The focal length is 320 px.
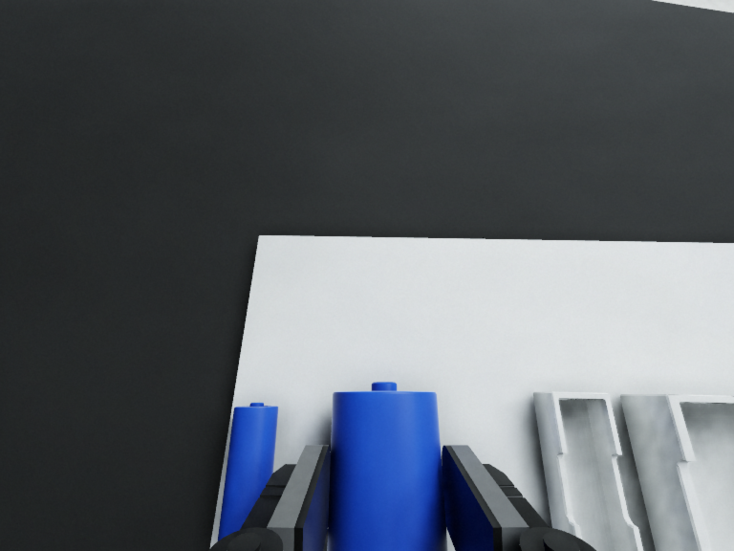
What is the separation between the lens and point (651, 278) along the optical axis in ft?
0.438

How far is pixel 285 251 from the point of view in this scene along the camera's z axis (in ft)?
0.458

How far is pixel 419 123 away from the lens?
0.565ft

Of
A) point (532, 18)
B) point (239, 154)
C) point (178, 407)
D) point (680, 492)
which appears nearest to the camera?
point (680, 492)

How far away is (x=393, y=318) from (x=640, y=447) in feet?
0.306

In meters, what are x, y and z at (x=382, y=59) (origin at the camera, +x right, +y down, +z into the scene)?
(0.009, -0.126, 0.189)

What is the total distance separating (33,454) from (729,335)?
0.267m

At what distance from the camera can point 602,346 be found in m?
0.124

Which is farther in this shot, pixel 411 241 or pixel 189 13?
pixel 189 13

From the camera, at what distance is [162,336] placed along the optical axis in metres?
0.134

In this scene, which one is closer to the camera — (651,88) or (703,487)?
(703,487)

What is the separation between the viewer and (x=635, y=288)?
132 millimetres

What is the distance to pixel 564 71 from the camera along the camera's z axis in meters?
0.184

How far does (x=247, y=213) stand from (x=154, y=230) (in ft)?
0.142

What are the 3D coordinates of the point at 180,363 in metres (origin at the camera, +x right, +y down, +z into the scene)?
(-0.075, 0.036, 0.130)

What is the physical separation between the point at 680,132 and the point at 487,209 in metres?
0.115

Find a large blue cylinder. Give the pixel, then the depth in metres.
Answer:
(403, 472), 0.082 metres

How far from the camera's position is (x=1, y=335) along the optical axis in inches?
5.32
